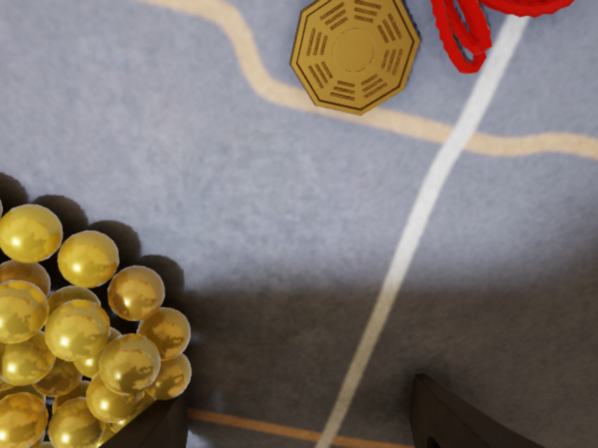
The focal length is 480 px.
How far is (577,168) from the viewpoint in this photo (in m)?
0.097

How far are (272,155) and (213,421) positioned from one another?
0.242 feet

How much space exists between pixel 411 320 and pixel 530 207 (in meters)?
0.035

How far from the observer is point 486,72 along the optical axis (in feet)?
0.286

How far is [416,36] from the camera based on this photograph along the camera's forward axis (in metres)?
0.080

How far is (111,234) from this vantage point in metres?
0.099

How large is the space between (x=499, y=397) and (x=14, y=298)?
0.372 feet

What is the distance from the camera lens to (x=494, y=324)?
11.4 centimetres

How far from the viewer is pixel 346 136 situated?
0.300ft

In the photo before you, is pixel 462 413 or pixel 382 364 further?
pixel 382 364

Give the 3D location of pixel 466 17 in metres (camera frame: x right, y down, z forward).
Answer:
(0.027, -0.034, 0.079)

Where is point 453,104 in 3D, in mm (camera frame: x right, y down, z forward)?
(28, -22, 90)

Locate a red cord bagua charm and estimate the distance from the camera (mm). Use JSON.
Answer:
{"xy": [361, 63], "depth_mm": 83}

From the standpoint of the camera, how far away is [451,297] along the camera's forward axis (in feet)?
0.359

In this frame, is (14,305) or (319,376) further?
(319,376)

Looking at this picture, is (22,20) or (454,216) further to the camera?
(454,216)

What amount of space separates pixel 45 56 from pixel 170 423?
0.077m

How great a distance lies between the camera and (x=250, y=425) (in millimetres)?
125
